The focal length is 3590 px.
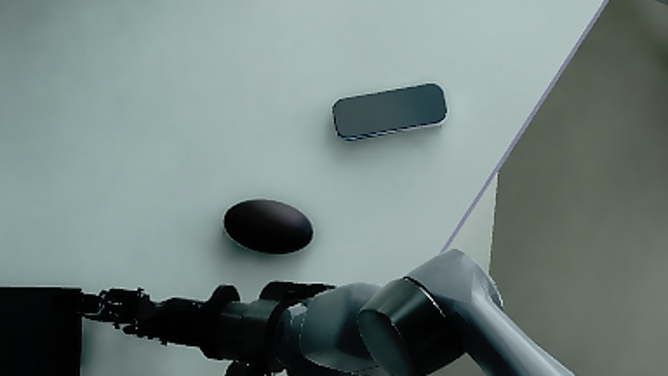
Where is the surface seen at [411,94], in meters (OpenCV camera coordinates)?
(0.084, -0.101, 3.892)

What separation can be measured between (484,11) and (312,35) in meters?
0.190

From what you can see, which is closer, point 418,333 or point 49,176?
point 418,333

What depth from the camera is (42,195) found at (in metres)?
3.884

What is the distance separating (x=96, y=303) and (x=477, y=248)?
0.683 m

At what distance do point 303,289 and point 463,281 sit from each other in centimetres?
41.4

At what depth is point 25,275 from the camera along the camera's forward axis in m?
3.859

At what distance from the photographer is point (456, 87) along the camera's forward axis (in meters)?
3.909

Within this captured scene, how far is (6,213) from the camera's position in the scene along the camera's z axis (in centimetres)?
387.9

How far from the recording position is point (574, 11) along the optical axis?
393.0 cm

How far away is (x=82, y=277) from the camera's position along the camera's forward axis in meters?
3.858

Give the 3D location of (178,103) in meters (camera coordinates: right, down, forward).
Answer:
(-0.170, -0.092, 3.910)

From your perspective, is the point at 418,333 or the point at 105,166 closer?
the point at 418,333

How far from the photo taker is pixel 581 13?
3.930 metres

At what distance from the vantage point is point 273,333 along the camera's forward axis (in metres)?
3.714

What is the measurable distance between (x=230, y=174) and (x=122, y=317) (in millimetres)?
228
